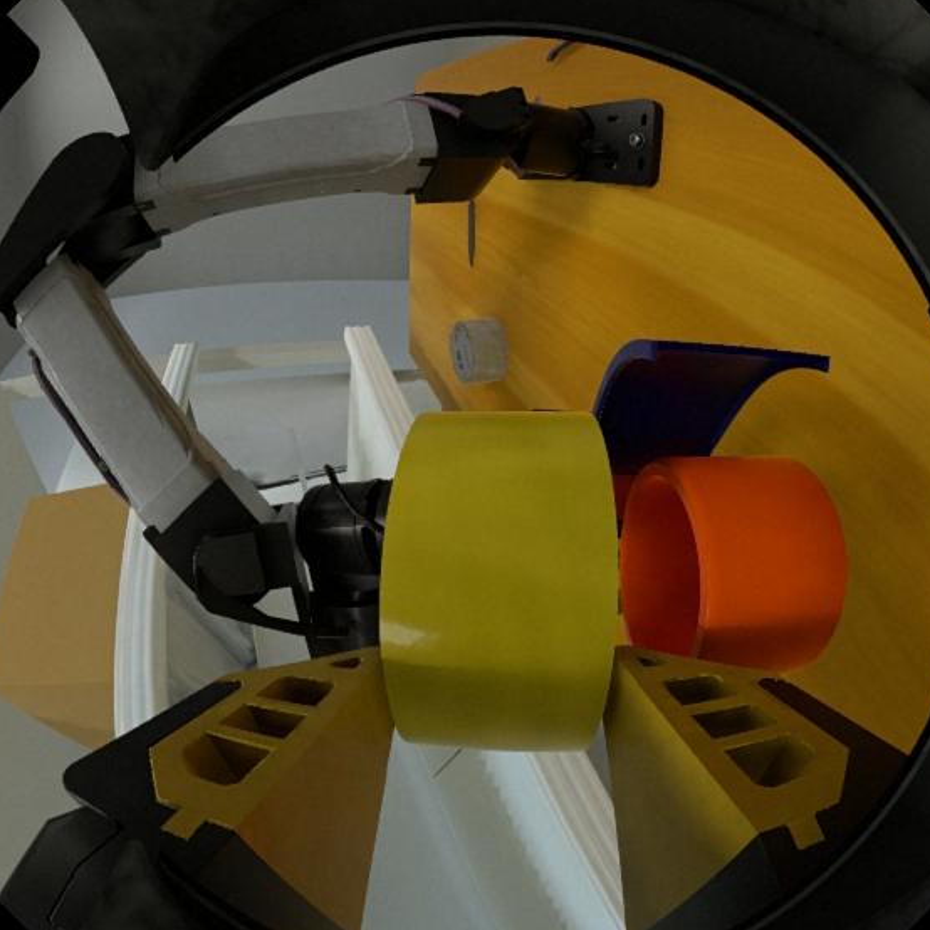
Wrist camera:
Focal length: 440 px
The span of the yellow tape roll near <497, 581> from edge to edge is 45 millimeters.
The clear tape roll near <487, 338> sits 526 millimeters from the camera.
The straight-line distance between the clear tape roll near <487, 338> and the yellow tape roll near <497, 581> is 479 millimeters.
